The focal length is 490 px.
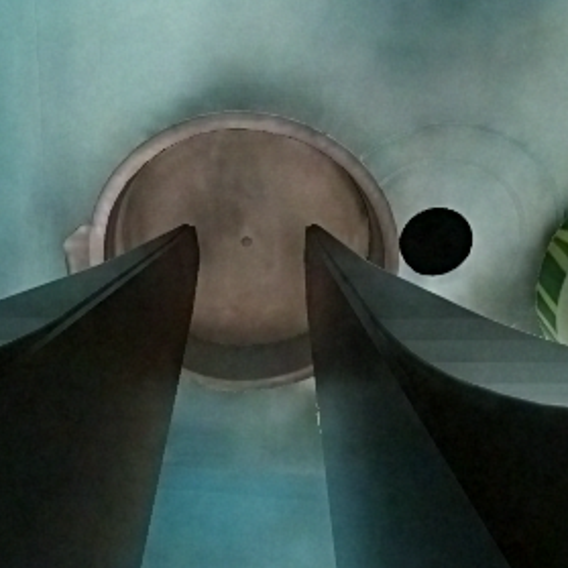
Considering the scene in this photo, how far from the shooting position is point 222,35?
9.2cm

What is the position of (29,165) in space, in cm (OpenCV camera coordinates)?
(-5.5, -2.7, 10.1)

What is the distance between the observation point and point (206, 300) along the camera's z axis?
4.83 inches

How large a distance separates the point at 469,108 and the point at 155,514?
12.5cm

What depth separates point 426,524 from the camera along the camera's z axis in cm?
3.5

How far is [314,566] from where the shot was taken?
0.137 m

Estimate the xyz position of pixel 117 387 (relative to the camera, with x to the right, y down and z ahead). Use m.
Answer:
(-0.021, 0.011, 0.065)

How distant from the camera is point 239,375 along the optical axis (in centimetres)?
12.2

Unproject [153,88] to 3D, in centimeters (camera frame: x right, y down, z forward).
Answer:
(-2.8, -4.3, 9.8)

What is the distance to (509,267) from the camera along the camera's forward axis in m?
0.125

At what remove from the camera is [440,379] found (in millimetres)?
32

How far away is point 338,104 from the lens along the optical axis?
0.100m

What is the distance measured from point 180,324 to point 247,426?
5.7 cm

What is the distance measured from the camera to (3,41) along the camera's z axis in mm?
83
